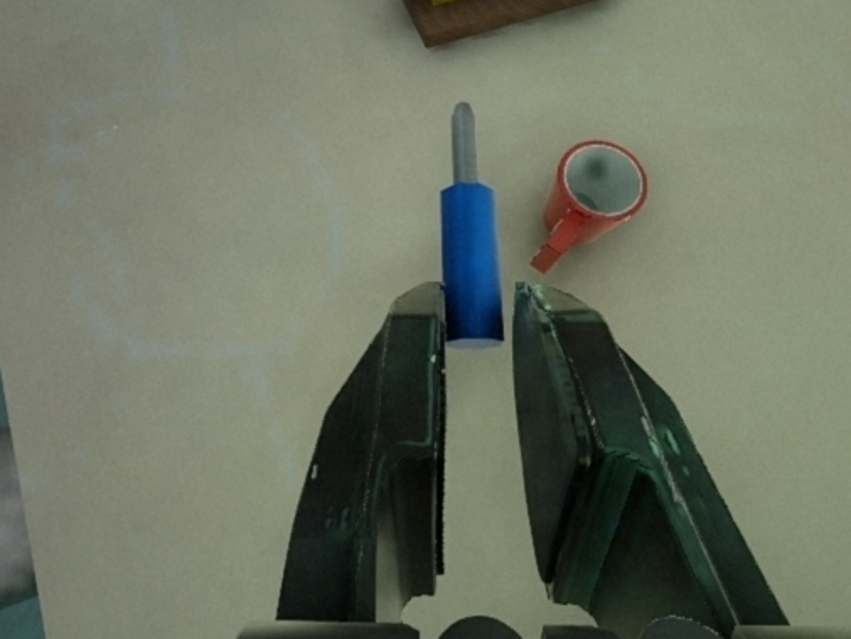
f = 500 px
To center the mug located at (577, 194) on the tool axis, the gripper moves 4.3 centimetres to the right and 1.1 centimetres down.
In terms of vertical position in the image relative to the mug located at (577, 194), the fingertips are further down.
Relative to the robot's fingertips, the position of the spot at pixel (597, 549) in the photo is lower.
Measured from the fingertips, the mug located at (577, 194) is 9.0 centimetres away.
